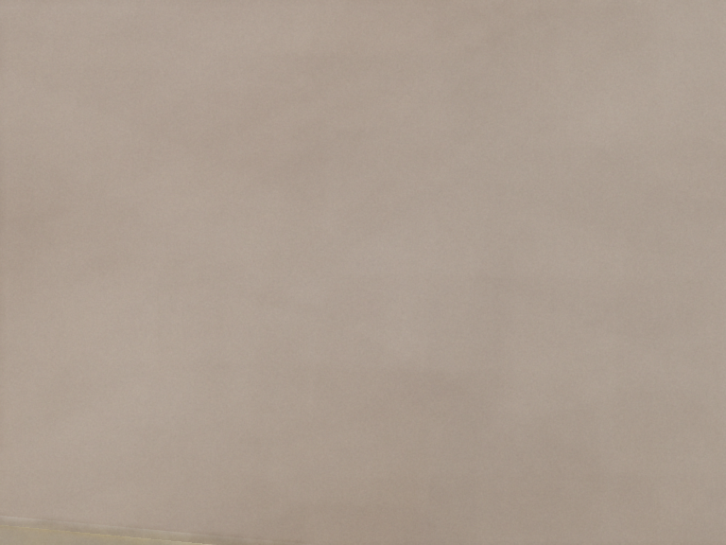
Say the depth of the spot at column 699, row 482. Round it. Use a full sentence.
=> The range from the camera to the spot at column 699, row 482 is 7 centimeters.
What is the distance between the camera and the spot at column 35, row 128? Round it. Use a full sentence.
=> The depth at the spot at column 35, row 128 is 7 centimeters.
How far does the spot at column 35, row 128 sit from the spot at column 422, row 68? Round it. Use a full sentence.
=> The vector from the spot at column 422, row 68 to the spot at column 35, row 128 has a length of 3 centimeters.
What's the distance from my viewpoint to the spot at column 401, row 111? Round it. Use a full sentence.
=> The spot at column 401, row 111 sits 7 centimeters from the camera.
I want to know how far the spot at column 422, row 68 is from the camera. Round it. Use a full sentence.
=> Looking through the camera, the spot at column 422, row 68 is about 7 centimeters away.
